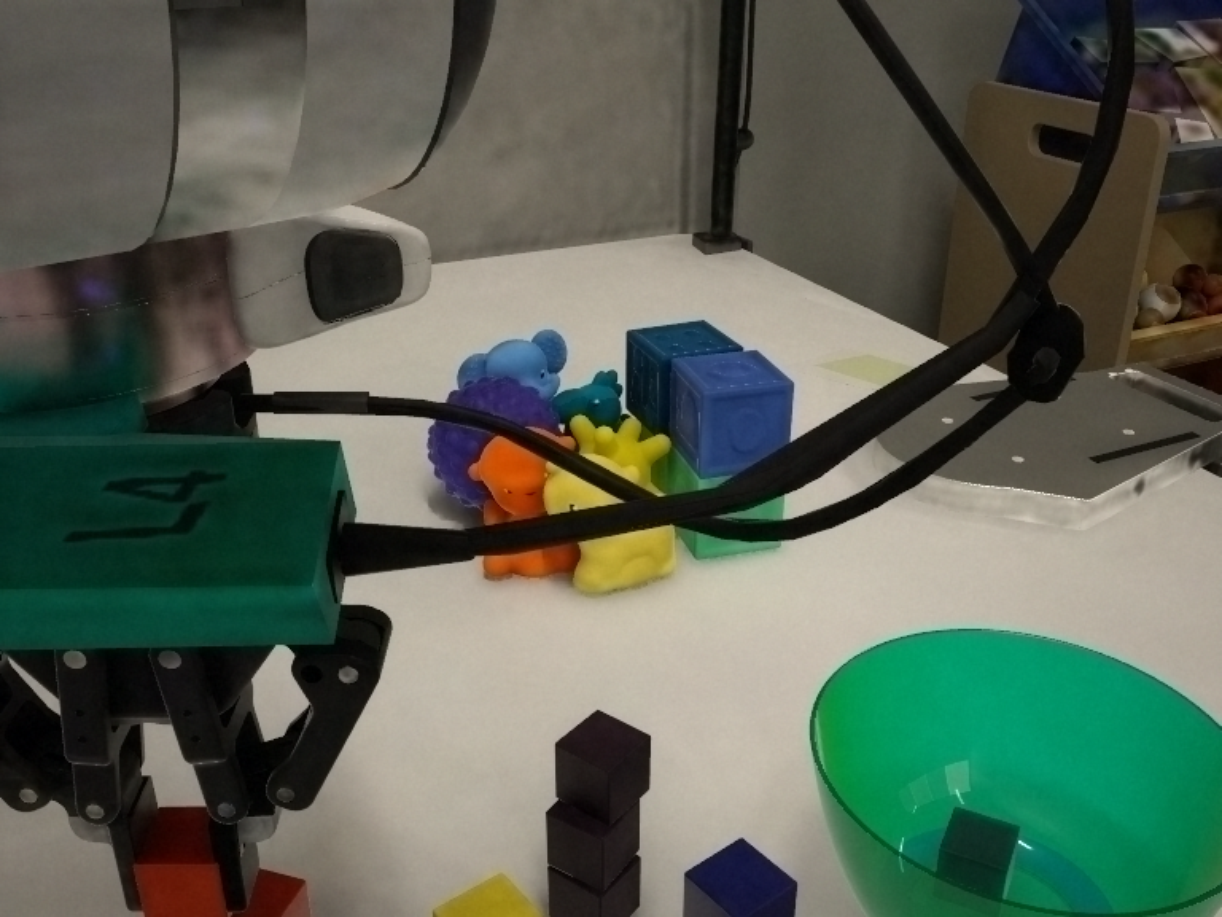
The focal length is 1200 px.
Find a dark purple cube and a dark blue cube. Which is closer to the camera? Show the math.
Dark purple cube: at (621, 750), depth: about 42.8 cm
Dark blue cube: at (643, 378), depth: about 72.5 cm
Depths: 42.8 < 72.5
Answer: dark purple cube
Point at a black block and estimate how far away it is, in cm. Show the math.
Position in the image: (622, 895)
Opposite edges: (547, 885), (641, 885)
Span in the image = 641 - 547 = 94 px
Physical span: about 3.6 cm
Distance from the camera = focal length * physical span / span in the image = 1200 * 3.6 / 94 = 46.0 cm
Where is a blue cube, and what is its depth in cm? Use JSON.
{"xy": [710, 427], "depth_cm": 66.0}
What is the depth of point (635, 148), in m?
1.286
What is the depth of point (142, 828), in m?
0.365
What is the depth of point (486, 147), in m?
1.216
